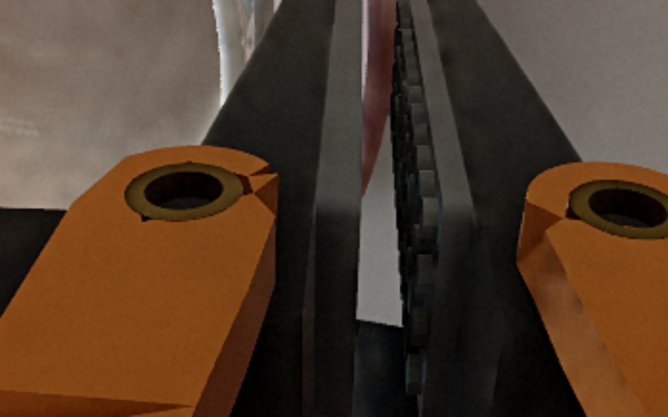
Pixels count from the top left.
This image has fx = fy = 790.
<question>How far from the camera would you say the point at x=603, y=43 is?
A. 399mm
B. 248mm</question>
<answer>B.</answer>
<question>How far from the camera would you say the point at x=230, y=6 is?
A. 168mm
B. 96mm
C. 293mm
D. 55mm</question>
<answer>B.</answer>
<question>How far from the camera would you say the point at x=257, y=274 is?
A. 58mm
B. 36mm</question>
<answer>B.</answer>
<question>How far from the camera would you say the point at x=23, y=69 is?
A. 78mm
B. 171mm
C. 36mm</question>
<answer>B.</answer>
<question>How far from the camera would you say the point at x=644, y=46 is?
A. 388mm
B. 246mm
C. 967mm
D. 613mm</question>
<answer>B.</answer>
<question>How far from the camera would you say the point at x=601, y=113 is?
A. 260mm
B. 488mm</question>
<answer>A.</answer>
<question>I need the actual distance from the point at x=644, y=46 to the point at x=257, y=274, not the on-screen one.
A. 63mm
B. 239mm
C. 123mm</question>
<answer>B.</answer>
